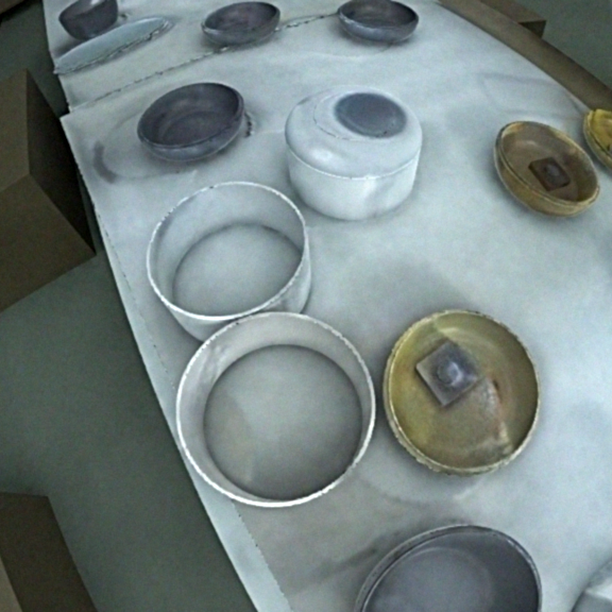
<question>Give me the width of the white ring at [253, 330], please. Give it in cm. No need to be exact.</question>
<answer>15</answer>
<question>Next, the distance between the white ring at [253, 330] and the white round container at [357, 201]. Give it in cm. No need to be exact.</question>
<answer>17</answer>
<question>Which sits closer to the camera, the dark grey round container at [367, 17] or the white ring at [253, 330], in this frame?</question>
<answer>white ring</answer>
